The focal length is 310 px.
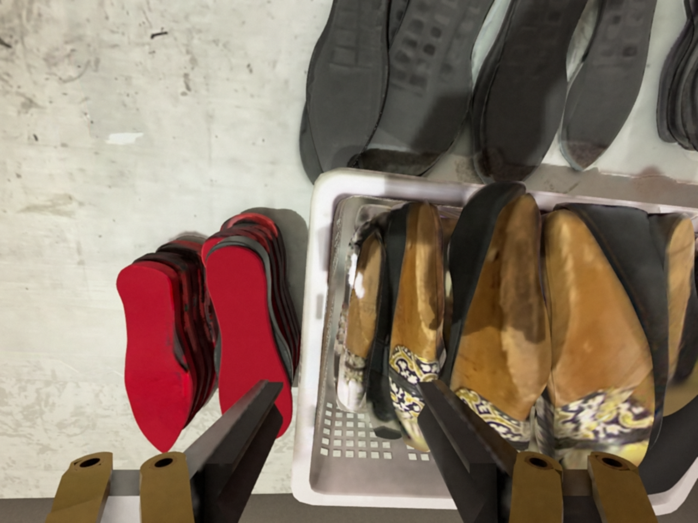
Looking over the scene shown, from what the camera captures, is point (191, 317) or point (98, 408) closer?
point (191, 317)

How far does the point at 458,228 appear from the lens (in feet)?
0.736

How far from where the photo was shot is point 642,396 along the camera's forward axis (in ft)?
0.599

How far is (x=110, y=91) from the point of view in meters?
0.331

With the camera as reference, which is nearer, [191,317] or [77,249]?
[191,317]

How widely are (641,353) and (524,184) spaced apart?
0.119m

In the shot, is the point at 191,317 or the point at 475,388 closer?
the point at 475,388

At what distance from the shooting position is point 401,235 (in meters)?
0.284

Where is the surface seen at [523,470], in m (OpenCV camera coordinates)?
(0.042, 0.050, 0.074)

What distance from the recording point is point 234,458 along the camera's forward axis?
0.088 metres

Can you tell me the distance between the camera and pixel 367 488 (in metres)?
0.327

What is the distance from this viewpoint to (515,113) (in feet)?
1.093

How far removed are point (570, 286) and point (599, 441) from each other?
9.9 cm

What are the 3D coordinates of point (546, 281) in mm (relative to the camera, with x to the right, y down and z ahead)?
(116, 12, 181)

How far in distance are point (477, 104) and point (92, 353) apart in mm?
580

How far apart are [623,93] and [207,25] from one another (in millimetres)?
458

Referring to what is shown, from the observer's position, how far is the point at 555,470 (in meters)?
0.073

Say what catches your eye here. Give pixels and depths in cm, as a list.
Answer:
- grey rubber outsole [349,65]: 30.5 cm
- brown shoe form [497,351]: 17.6 cm
